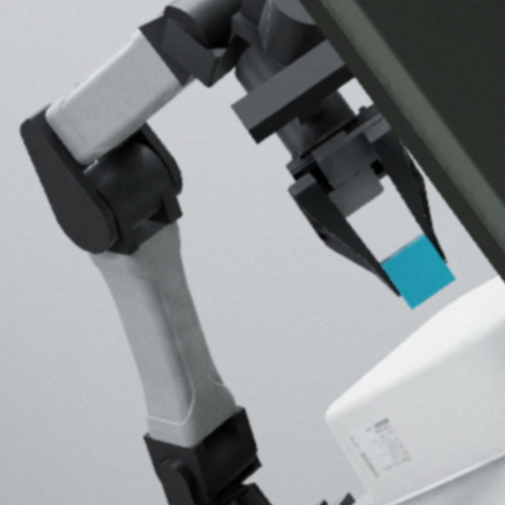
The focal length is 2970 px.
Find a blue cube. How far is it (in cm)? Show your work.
Location: (412, 273)
Endpoints: (401, 247), (433, 294)
Size in pixels = √((433 − 401)² + (294 − 247)²) = 57 px
Real size ≈ 4.4 cm
Distance = focal length × real size / size in pixels = 2970 × 4.4 / 57 = 229.3 cm
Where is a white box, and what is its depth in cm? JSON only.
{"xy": [416, 402], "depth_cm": 229.0}
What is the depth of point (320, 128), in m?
2.184
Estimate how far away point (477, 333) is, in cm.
221.9
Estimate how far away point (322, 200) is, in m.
2.160
